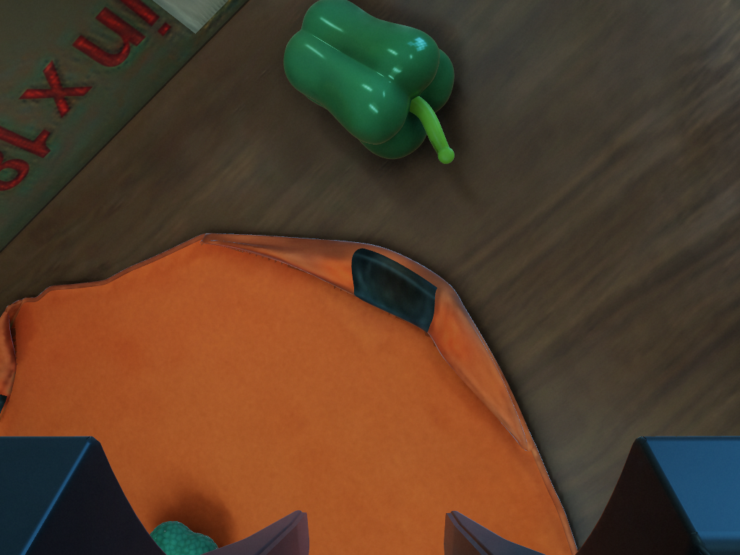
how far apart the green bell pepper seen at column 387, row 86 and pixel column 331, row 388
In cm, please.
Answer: I get 11.9 centimetres.
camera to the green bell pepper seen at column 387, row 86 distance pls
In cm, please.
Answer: Roughly 23.1 centimetres.
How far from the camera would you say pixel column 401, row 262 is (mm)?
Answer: I'd say 262 millimetres.
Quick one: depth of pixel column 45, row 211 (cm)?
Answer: Close to 32.7 centimetres.
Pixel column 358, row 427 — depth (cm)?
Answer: Around 27.0 centimetres.
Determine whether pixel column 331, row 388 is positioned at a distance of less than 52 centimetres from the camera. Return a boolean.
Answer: true
